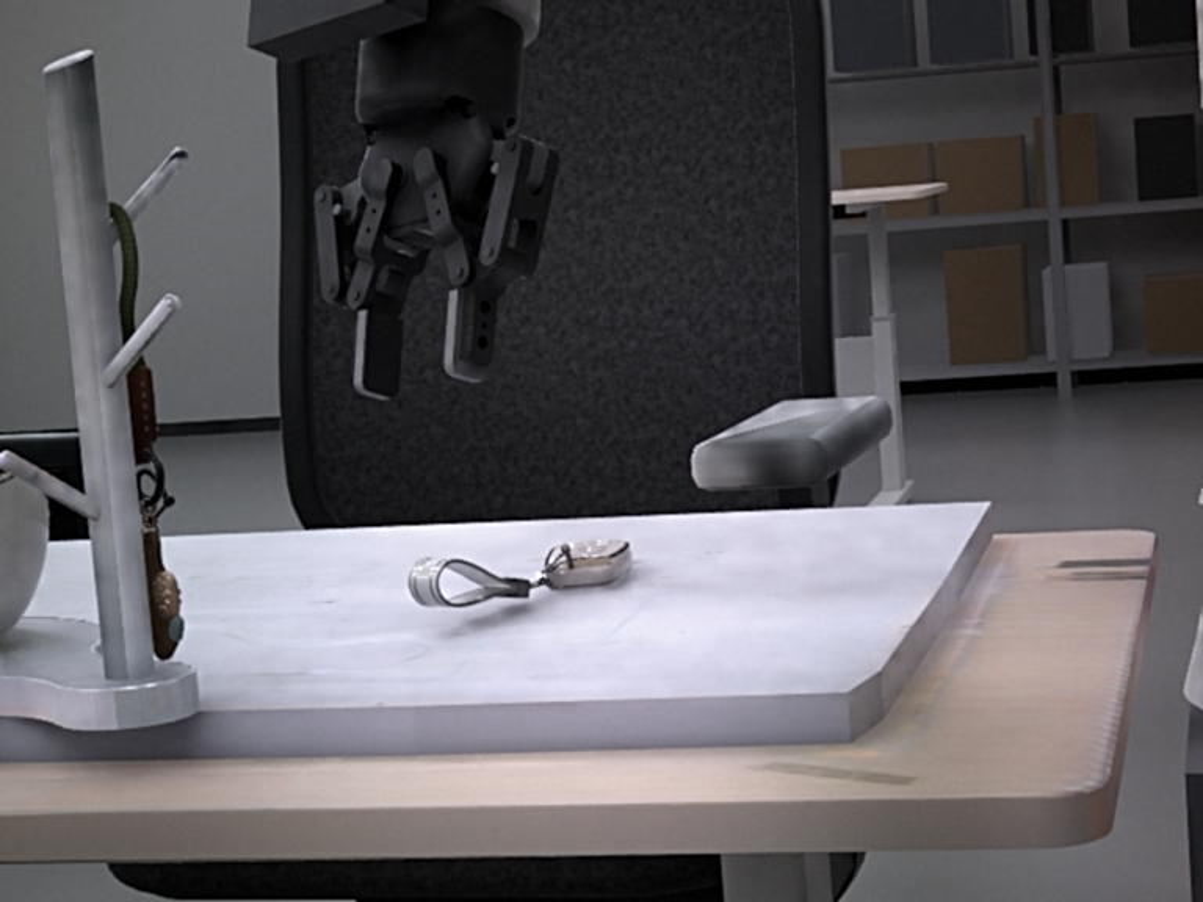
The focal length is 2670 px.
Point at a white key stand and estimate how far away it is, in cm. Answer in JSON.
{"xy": [110, 655], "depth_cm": 106.5}
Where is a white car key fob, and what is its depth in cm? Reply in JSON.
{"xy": [583, 572], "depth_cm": 129.5}
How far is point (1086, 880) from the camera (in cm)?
297.4
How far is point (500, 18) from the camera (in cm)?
120.4
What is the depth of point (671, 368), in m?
2.16
